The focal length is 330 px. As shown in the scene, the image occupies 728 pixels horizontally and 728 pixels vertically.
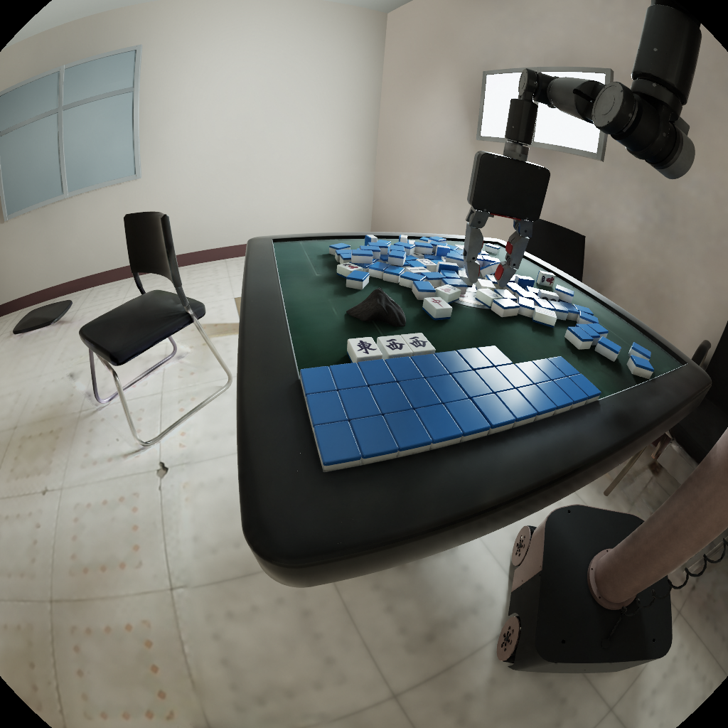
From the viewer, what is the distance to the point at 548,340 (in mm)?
522

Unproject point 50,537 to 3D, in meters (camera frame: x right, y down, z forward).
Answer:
(-1.183, 0.655, 0.713)

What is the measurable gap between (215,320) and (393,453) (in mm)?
2090

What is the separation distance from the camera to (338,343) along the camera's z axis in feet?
1.522

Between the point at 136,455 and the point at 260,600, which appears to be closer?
the point at 260,600

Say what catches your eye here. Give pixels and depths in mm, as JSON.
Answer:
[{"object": "tile", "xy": [520, 405], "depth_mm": 343}]

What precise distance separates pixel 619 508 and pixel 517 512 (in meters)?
1.282

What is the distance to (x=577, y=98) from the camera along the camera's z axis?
0.267m

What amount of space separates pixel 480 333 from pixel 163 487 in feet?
3.910

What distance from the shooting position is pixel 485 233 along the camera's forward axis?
221.0 cm

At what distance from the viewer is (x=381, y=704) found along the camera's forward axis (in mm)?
529

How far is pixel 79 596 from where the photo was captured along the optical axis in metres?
0.594

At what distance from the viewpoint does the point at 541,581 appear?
24.40 inches

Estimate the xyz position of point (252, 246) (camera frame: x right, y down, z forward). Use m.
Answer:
(-0.307, -0.324, 0.837)

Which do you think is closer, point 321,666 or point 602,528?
point 321,666

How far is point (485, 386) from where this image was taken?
0.368 metres

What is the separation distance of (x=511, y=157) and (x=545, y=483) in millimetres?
528

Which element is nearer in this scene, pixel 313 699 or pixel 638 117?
pixel 638 117
